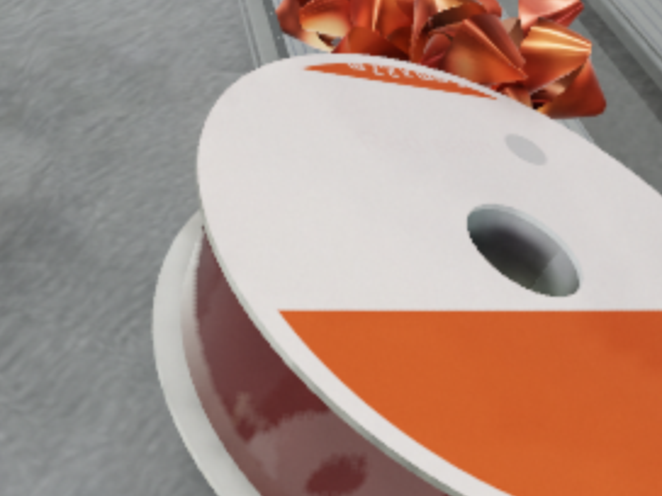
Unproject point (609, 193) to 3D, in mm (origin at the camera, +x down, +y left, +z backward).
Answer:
(-10, -51, -146)

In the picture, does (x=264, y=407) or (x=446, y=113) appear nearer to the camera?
(x=264, y=407)

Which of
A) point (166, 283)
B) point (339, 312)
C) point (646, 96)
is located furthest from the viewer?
point (646, 96)

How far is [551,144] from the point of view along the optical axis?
0.497 ft

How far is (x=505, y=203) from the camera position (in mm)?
128

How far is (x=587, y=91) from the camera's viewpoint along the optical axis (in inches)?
6.94

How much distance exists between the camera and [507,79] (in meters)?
0.157

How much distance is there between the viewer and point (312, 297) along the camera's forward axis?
9.4cm

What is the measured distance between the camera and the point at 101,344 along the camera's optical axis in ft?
0.593

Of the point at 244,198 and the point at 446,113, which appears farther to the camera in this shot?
the point at 446,113

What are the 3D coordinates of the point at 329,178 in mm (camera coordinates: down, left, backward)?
(-10, 0, -114)

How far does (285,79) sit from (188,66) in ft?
0.444

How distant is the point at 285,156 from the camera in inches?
4.46

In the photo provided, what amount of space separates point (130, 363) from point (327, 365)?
10.0cm

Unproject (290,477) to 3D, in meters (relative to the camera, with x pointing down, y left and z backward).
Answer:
(0.027, 0.005, -0.095)

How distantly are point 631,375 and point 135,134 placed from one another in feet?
0.545

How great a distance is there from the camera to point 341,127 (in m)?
0.125

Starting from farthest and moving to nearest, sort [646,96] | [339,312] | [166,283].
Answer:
[646,96] → [166,283] → [339,312]

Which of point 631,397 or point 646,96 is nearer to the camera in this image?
point 631,397

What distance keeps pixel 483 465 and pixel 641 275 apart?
0.058 metres

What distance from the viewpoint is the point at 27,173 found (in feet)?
0.735

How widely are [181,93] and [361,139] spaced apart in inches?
5.29

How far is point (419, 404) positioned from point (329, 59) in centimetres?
7.4
